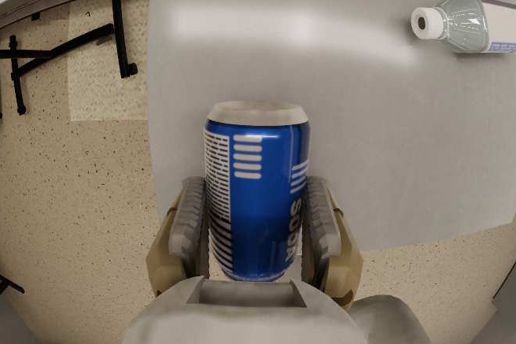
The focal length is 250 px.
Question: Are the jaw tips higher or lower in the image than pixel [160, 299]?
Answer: Higher.

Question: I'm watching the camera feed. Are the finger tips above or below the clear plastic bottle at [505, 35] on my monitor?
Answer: Below.

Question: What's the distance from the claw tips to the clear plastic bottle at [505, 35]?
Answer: About 29cm.

